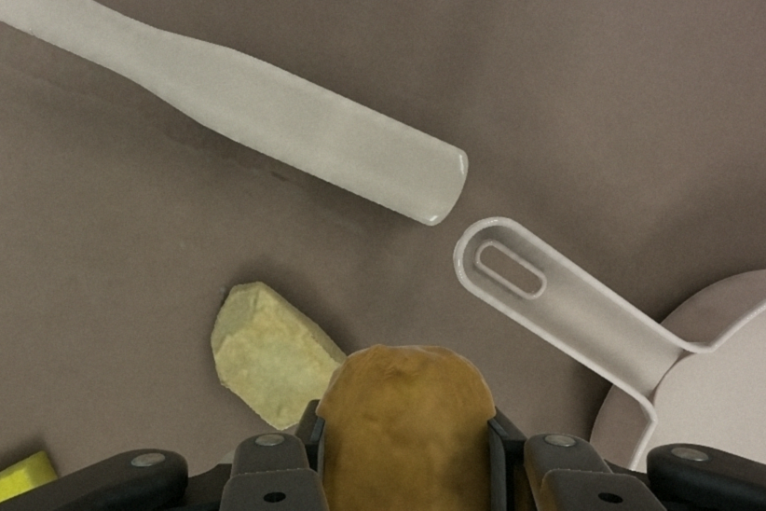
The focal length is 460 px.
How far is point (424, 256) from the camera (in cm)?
26.3
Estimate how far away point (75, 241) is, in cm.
26.2
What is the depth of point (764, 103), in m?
0.252
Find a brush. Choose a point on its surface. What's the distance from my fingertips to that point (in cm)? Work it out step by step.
Where the fingertips would meet: pixel (398, 434), depth ≈ 12.3 cm
Brush: pixel (265, 109), depth ≈ 20.1 cm
Ahead = object depth - fingertip depth = 20.1 - 12.3 = 7.8 cm
Right of the fingertips ≈ -5.3 cm
Down from the fingertips ≈ -10.9 cm
Total distance = √(ahead² + right² + down²) = √(7.8² + (-5.3)² + (-10.9)²) = 14.4 cm
